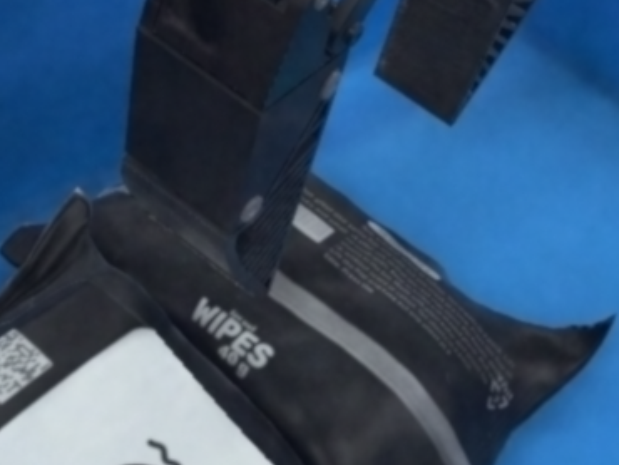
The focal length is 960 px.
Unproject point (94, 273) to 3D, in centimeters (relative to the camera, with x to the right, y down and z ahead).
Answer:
(-4.7, 0.9, 20.9)

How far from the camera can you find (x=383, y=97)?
335mm

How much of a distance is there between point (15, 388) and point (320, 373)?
68 millimetres

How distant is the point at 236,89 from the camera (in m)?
0.147

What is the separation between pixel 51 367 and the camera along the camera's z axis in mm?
188

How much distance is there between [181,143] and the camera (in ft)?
0.529

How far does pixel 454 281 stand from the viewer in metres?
0.279

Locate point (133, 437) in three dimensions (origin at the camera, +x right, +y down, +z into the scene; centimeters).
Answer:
(-3.4, 4.0, 18.3)

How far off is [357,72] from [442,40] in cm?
10.0

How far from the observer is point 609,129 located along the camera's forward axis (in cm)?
33.6

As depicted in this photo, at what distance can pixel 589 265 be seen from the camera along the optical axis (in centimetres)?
29.0

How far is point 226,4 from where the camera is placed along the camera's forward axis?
143mm

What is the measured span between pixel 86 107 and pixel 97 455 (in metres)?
0.129

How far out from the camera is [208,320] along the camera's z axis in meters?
0.221

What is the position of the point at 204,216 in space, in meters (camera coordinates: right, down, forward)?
(-0.018, -0.003, 0.169)
